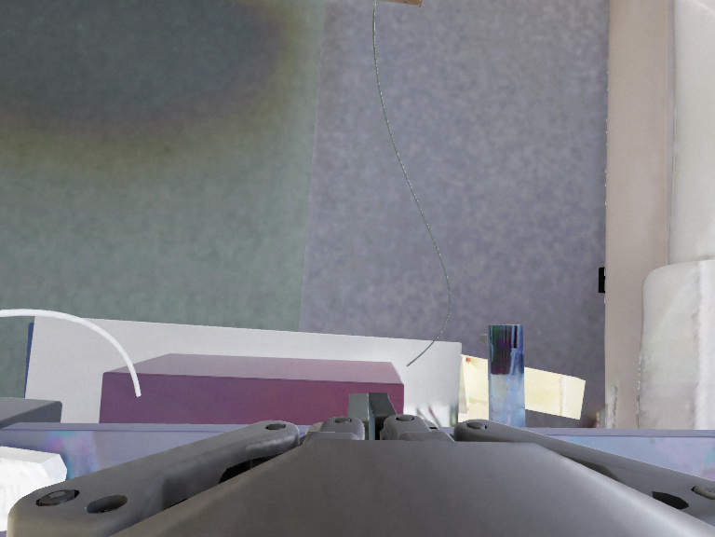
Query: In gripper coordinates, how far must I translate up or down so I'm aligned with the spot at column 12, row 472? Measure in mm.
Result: 32 millimeters down.
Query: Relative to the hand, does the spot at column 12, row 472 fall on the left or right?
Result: Left.
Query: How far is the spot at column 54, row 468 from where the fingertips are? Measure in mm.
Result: Roughly 154 millimeters.
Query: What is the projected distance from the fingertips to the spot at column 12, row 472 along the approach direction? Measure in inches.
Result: Roughly 1.3 inches.
